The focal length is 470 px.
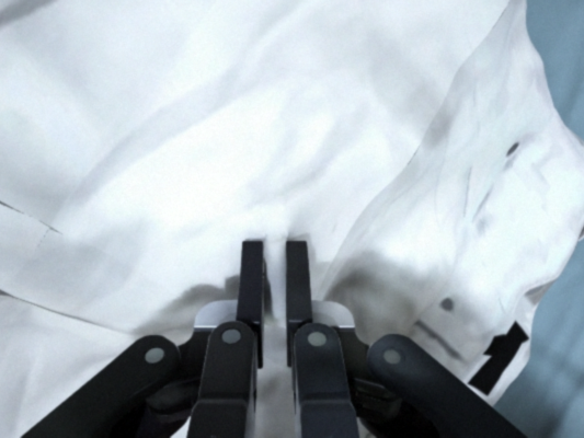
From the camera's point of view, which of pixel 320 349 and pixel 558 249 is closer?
pixel 320 349

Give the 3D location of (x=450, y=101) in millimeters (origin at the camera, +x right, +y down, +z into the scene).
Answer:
(71, -53, 210)

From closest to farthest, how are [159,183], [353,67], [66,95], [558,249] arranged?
[66,95], [159,183], [353,67], [558,249]

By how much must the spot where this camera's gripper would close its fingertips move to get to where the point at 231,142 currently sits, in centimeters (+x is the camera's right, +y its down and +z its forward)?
(-1.6, -4.2, 0.0)

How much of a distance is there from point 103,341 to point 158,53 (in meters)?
0.11

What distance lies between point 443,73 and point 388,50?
32mm

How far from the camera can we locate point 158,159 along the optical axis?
15.4cm

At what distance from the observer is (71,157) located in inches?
5.25

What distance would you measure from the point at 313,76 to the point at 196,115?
50 mm

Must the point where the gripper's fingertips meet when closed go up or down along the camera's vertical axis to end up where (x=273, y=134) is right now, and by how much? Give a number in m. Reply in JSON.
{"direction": "up", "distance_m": 0.046}

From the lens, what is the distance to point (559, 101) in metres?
0.33

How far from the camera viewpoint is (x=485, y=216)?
281 millimetres

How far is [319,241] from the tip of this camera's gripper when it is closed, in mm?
27

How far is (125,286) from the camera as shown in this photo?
6.27 inches

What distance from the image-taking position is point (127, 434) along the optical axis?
12.0cm

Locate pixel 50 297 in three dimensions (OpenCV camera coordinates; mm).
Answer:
(-77, 25, 146)

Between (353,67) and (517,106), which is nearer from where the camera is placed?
(353,67)

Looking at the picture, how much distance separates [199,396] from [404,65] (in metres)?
0.15

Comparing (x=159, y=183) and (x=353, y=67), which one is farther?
(x=353, y=67)

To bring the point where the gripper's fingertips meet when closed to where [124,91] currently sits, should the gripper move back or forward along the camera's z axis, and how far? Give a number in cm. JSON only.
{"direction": "back", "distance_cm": 2.3}

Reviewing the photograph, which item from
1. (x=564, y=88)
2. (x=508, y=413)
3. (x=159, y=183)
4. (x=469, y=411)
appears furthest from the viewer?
(x=508, y=413)

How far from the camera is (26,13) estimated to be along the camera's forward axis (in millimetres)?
120

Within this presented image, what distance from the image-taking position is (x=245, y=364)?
0.369ft

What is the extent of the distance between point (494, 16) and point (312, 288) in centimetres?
14.5

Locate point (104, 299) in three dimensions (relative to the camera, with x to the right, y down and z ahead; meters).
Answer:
(-0.065, 0.028, 0.159)

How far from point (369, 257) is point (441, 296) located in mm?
58

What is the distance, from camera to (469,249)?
0.901 feet
